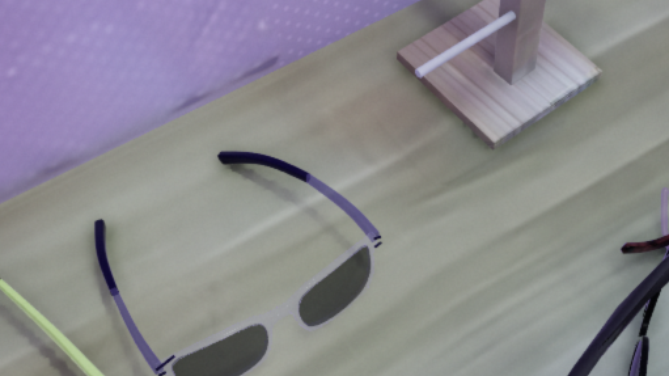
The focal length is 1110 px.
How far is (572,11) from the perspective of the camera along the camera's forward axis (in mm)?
758

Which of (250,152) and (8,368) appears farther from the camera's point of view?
(250,152)

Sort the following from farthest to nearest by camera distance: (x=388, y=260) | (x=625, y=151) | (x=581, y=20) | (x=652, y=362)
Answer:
1. (x=581, y=20)
2. (x=625, y=151)
3. (x=388, y=260)
4. (x=652, y=362)

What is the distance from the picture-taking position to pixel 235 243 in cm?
65.5

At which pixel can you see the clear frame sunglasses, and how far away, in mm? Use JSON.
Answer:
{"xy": [190, 375], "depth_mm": 583}

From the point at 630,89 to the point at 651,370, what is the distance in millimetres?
201

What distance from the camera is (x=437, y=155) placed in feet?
2.26

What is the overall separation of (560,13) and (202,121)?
0.837ft

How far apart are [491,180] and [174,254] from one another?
19.6 centimetres

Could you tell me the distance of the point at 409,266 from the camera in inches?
25.35

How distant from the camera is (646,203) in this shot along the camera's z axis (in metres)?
0.67

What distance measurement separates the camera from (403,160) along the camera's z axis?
2.256 feet

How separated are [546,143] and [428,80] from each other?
0.09 metres

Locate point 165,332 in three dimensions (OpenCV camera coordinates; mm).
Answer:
(-94, 80, 623)

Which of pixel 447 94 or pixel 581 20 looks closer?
pixel 447 94

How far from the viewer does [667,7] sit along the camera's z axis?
2.489ft

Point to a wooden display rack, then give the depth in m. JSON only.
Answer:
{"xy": [499, 77], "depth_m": 0.713}

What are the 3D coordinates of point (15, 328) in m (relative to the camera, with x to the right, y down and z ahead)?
(-0.177, 0.078, 0.626)

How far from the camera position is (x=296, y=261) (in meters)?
0.65
